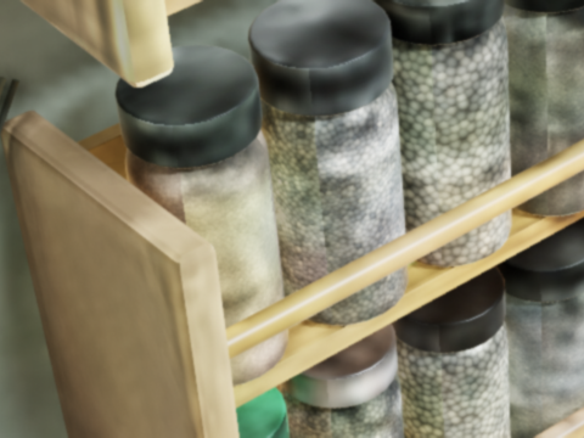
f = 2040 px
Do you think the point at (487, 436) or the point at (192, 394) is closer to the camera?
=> Going with the point at (192, 394).
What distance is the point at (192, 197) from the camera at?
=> Estimated at 62.4 cm.
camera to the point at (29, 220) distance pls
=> Roughly 66.6 cm from the viewpoint.
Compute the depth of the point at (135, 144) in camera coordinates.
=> It's about 62.1 cm away.
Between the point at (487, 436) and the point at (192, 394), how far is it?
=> About 18.1 cm.
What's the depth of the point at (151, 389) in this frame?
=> It's roughly 64.9 cm from the lens.
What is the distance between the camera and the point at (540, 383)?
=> Estimated at 78.5 cm.
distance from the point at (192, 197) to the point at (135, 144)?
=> That's roughly 2.4 cm.
